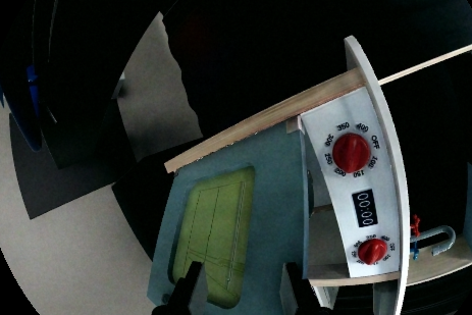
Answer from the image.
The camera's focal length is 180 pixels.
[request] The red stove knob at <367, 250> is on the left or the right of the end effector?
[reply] Should be right.
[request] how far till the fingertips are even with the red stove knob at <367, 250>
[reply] About 6.0 centimeters, forward only.
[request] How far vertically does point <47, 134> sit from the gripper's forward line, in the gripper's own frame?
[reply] Point <47, 134> is 10.8 centimeters up.
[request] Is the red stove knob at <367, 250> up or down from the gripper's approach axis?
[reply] It's down.
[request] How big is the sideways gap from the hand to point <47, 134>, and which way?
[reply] 39.8 centimeters left to line up with point <47, 134>.
